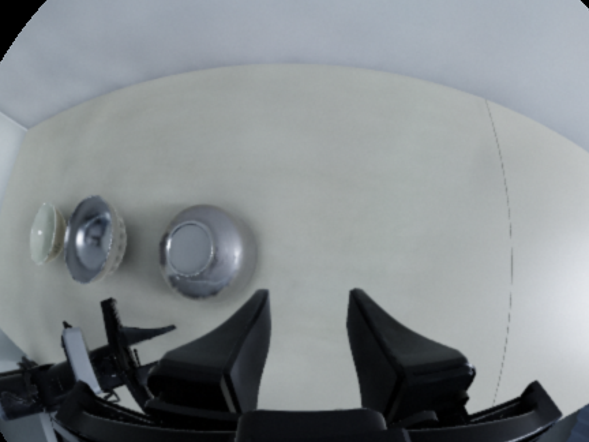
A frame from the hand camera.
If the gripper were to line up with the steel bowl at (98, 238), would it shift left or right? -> left
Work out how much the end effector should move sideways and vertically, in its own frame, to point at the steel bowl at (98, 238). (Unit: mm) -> left 366 millimetres, down 36 millimetres
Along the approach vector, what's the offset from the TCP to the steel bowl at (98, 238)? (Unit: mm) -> 213 millimetres
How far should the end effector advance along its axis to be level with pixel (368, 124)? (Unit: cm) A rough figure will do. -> 30 centimetres
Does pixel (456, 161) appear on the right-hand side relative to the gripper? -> yes
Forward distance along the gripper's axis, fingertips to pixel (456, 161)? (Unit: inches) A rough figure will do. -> 11 inches
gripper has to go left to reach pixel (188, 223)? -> yes
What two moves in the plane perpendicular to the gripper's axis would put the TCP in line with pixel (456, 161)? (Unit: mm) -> right 243 millimetres, up 70 millimetres
